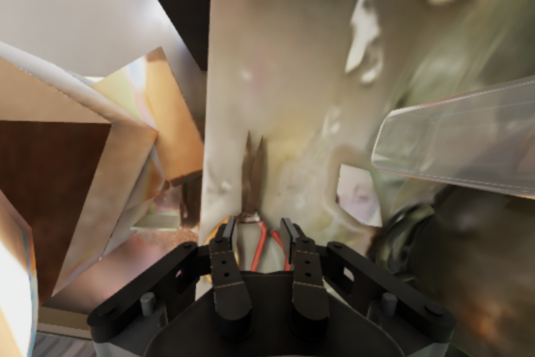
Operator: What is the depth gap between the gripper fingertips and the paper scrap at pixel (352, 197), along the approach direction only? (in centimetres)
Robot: ~6.1 centimetres.
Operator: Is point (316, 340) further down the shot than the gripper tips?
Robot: Yes.
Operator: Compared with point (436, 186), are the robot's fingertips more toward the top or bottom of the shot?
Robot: Bottom.
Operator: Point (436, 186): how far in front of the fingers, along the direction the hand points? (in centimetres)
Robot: ~6.7 centimetres.
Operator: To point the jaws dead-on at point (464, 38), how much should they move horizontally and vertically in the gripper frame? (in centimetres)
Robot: 20.5 centimetres right, then 17.4 centimetres up.
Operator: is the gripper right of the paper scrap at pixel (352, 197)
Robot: No.
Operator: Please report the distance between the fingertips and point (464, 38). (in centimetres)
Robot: ~27.7 centimetres.
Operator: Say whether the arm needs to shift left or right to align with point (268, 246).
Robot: Right.
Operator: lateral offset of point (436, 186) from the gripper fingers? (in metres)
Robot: 0.215 metres right.
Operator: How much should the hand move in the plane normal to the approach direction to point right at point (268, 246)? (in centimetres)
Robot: 1.7 centimetres right, then 5.5 centimetres down.
